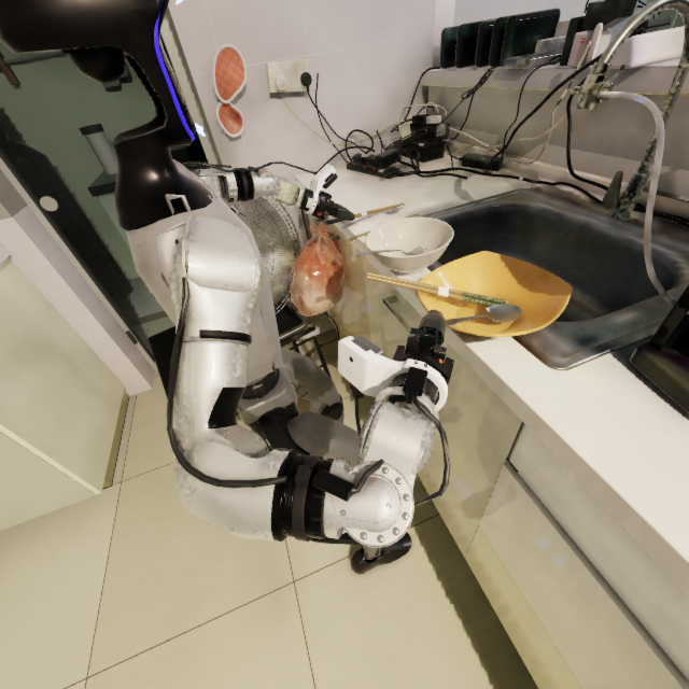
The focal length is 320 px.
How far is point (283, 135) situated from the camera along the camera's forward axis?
120.9 centimetres

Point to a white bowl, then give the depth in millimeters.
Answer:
(380,237), 687 millimeters

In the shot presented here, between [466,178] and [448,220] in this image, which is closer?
[448,220]

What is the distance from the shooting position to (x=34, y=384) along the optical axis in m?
1.07

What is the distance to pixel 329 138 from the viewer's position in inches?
49.96

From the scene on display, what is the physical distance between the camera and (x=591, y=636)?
454 mm

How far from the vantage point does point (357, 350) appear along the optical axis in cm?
33.1

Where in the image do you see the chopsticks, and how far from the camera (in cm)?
[430, 290], 49.4 cm

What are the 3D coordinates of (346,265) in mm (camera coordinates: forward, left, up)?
(1083, -5, 266)

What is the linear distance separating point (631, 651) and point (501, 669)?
603mm

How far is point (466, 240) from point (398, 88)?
792mm

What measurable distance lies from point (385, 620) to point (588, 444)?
86.9 centimetres

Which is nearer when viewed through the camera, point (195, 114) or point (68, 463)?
point (68, 463)

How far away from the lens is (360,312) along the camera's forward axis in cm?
111.1

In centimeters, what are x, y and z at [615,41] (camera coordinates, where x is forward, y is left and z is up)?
(47.8, -40.2, 45.0)

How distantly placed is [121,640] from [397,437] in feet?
4.12

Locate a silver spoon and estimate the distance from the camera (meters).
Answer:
(503, 317), 0.492 meters

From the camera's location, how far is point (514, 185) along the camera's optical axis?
93.0 cm

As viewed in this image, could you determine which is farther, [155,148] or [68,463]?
[68,463]

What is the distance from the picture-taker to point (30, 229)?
1159mm

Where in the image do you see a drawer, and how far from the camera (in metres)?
(573, 606), 0.472 metres
